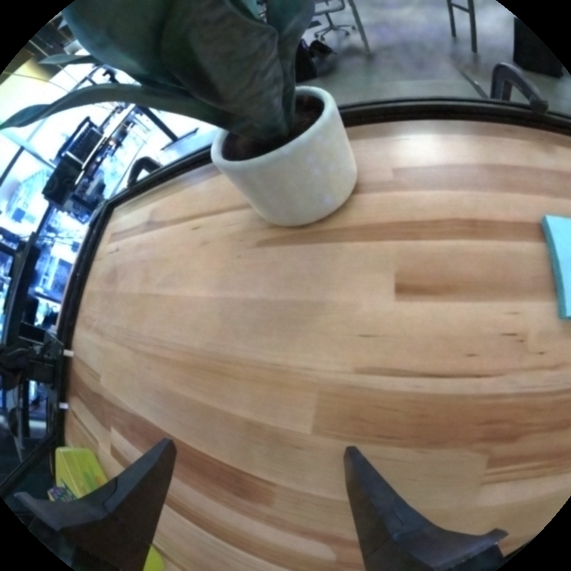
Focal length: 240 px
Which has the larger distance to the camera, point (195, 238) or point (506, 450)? It would be point (195, 238).
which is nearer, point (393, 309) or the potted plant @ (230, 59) I'd say the potted plant @ (230, 59).
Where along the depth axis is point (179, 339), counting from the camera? 20.9 cm or so.
